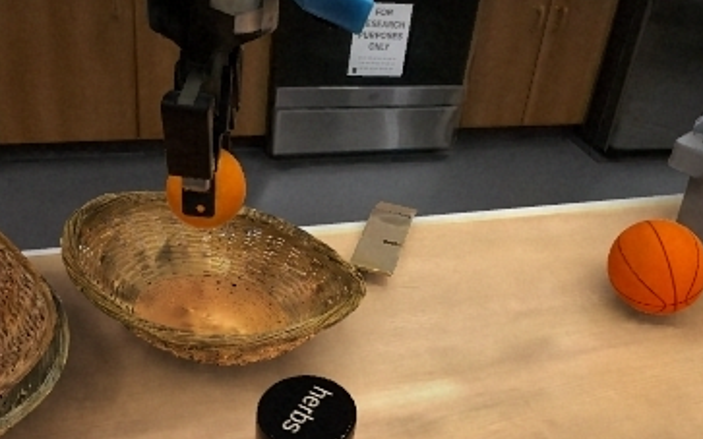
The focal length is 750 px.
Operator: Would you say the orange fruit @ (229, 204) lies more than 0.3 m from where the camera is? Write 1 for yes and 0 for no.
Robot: 1
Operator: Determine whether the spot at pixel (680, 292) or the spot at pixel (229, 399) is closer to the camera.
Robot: the spot at pixel (229, 399)
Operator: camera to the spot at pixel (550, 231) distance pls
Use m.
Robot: 0.782 m
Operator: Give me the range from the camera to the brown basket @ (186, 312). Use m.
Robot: 0.615 m
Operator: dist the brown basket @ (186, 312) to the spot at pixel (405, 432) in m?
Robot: 0.203 m
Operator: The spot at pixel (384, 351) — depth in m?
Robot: 0.602 m
